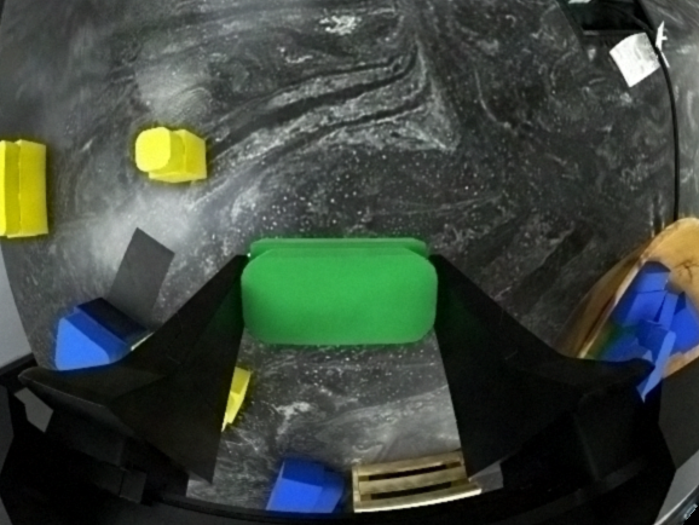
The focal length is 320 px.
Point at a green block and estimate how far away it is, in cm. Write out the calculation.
Position in the image: (364, 276)
Edge pixels: (240, 291), (437, 291)
Size in pixels = 437 - 240 = 197 px
Actual size: about 5.9 cm
Distance = focal length * actual size / size in pixels = 320 * 5.9 / 197 = 9.6 cm
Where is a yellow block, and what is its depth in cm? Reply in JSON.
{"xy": [18, 215], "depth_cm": 21.0}
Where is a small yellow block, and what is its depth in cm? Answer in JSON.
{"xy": [188, 151], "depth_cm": 21.0}
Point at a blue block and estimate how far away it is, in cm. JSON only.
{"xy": [681, 303], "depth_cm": 19.0}
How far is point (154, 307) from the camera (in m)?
0.249
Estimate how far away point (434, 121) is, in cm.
23.9
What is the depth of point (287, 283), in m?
0.093
